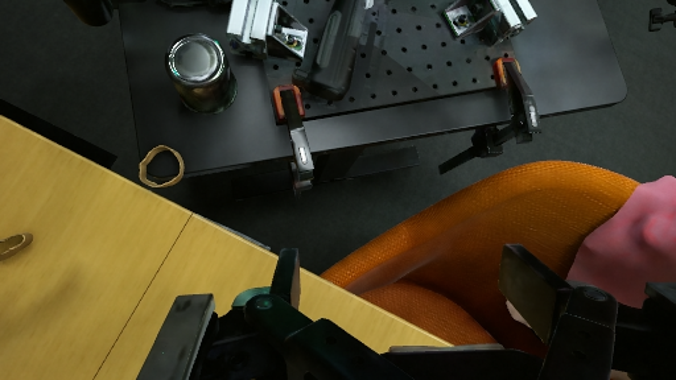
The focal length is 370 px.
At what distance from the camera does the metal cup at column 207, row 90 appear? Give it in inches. ~14 inches
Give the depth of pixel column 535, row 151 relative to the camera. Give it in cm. ~129 centimetres
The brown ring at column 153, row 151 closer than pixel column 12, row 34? yes
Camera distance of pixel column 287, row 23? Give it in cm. ~40 centimetres
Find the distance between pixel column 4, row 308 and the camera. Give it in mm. ~344 millimetres
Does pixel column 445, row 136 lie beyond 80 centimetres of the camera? yes
